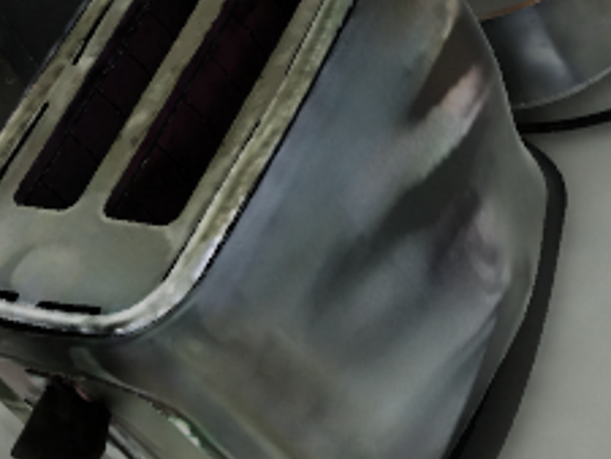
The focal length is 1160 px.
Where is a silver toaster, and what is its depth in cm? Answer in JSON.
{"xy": [329, 329], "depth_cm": 41.2}
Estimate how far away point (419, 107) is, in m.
0.440
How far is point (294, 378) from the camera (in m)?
0.405
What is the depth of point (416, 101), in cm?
43.9
